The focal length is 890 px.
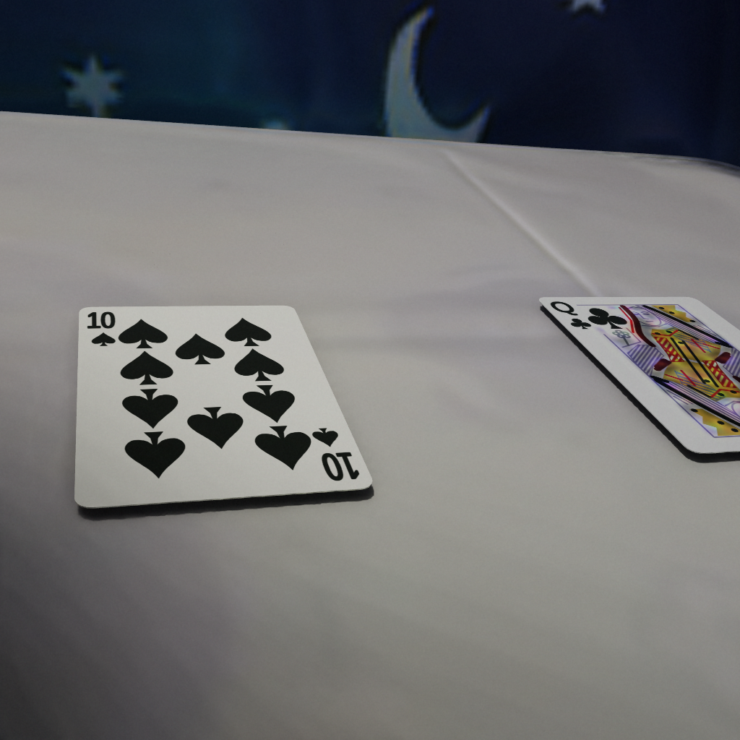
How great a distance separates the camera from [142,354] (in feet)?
0.699

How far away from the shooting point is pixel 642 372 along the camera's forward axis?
0.772ft

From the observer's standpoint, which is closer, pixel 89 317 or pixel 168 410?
pixel 168 410

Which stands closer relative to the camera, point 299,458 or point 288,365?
point 299,458

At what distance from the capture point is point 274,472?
0.176 meters

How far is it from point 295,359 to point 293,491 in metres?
0.055

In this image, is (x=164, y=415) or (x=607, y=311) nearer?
(x=164, y=415)

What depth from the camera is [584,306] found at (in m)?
0.271

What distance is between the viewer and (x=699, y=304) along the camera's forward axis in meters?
0.284

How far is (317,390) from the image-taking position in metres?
0.207

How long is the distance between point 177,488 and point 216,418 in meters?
0.026

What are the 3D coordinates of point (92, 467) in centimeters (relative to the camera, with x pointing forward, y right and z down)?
(17.1, -5.3, 1.9)

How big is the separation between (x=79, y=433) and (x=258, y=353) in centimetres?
5.4

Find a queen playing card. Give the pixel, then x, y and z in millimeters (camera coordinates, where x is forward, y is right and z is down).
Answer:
(640, 346), at (250, 76, -7)

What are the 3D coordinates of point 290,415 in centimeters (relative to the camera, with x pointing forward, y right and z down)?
(19.6, -1.7, 1.0)

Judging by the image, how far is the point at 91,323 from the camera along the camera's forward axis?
224 mm

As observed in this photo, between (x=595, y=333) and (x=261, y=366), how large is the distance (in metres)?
0.100

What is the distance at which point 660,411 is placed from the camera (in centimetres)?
21.7
